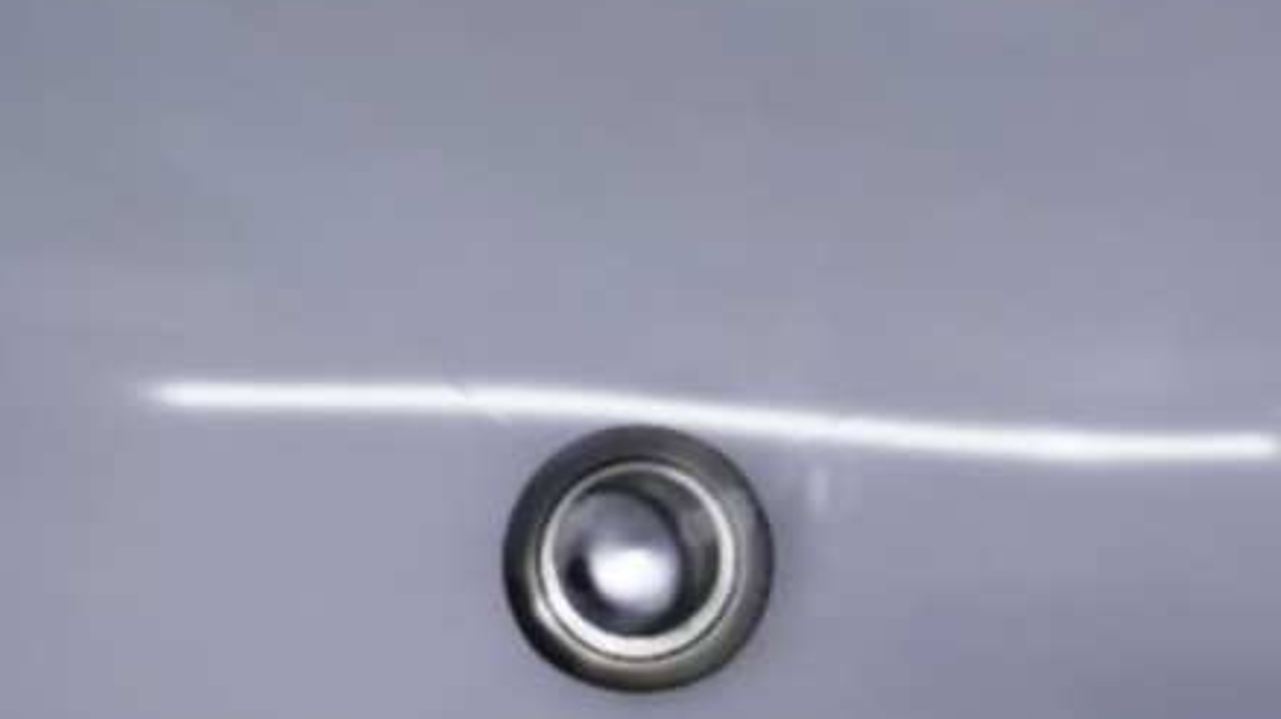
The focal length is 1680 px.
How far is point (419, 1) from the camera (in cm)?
38.1
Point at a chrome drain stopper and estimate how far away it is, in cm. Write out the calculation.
Position in the image: (641, 577)
Edge pixels: (552, 555), (721, 555)
Apparent size = 721 - 552 = 169 px
Physical size: about 3.8 cm
Depth = focal length * physical size / apparent size = 1680 * 3.8 / 169 = 37.8 cm
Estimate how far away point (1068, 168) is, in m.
0.386
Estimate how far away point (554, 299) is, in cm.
40.4
